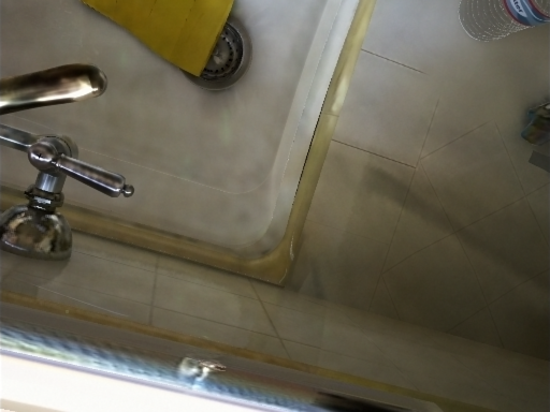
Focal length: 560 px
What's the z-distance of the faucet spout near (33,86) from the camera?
approximately 421 millimeters

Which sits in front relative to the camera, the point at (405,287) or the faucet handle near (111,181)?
the faucet handle near (111,181)

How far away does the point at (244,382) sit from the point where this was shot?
approximately 350 millimeters

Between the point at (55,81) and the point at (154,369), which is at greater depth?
the point at (55,81)

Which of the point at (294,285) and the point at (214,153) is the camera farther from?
the point at (214,153)

